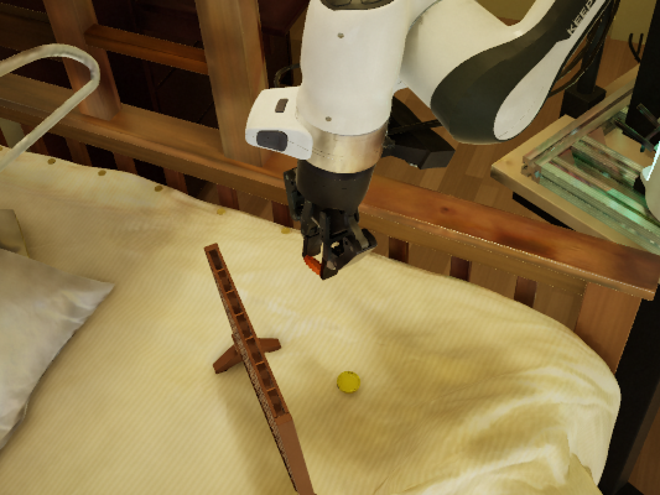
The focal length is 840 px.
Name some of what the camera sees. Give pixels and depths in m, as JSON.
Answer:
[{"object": "white clothes hanger", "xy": [69, 52], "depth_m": 0.750}]

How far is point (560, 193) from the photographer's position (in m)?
1.349

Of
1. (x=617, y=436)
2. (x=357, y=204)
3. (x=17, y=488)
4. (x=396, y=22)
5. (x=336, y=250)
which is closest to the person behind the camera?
(x=396, y=22)

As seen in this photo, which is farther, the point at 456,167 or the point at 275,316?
the point at 456,167

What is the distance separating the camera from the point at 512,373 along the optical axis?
43.03 inches

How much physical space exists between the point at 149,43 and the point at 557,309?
1392 mm

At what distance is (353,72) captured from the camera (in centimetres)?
70.1

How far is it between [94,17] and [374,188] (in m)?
0.490

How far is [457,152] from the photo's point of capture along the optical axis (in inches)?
104.04

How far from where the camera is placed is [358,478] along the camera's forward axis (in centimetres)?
102.9

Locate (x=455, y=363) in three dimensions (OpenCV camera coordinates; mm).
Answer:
(165, 153, 1115)

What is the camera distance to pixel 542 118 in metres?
2.739

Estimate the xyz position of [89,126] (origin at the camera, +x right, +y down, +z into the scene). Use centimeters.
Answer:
(-39.0, -19.6, 135.7)

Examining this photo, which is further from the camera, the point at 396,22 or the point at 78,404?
the point at 78,404

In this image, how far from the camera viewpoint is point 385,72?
713 millimetres

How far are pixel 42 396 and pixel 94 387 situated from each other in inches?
2.88

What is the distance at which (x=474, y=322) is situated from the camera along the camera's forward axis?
1.166 meters

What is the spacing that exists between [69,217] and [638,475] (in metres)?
1.342
